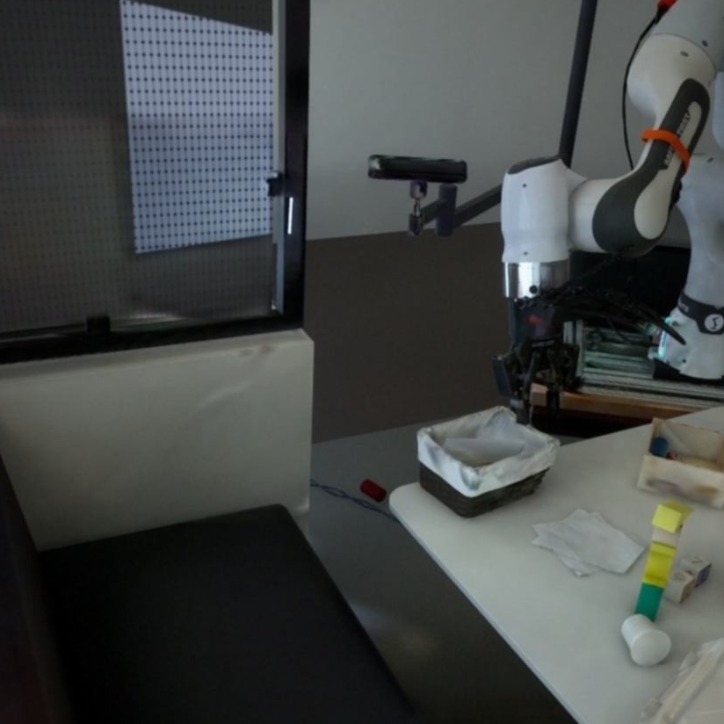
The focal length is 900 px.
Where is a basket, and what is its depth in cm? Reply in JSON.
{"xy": [453, 480], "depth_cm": 130.8}
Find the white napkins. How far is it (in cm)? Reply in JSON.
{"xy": [588, 543], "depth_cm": 128.8}
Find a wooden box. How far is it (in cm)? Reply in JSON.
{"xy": [686, 457], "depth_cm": 150.6}
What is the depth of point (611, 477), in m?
1.451
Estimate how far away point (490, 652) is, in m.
2.112
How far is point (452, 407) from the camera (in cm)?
311.5
